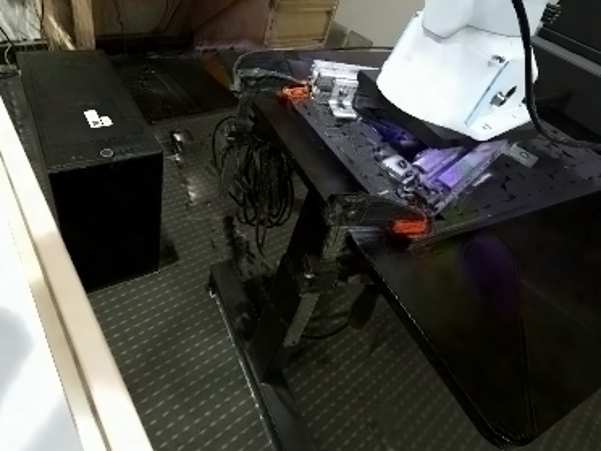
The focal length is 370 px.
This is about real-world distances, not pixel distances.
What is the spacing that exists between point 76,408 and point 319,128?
0.368m

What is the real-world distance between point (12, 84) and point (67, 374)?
1833mm

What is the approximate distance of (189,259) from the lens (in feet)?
3.894

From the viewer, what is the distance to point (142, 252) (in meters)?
1.023

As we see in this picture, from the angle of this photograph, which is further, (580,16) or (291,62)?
(580,16)

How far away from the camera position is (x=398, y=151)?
47.9 cm

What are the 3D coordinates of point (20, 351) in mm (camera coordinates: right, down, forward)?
(-304, 131, 399)

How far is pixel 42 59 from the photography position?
0.910 m

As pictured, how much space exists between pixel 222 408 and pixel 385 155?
0.768 meters

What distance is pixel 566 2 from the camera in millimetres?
733

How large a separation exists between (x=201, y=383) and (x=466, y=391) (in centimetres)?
80.7

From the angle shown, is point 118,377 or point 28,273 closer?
point 118,377

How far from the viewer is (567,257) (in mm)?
445

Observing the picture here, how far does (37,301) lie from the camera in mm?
293

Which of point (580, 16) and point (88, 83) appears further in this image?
point (88, 83)

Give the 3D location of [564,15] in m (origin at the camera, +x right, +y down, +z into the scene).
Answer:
(0.525, -0.430, 0.742)

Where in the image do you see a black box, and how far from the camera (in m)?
(83, 162), 0.715 m

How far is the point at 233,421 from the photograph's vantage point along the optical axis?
37.26 inches
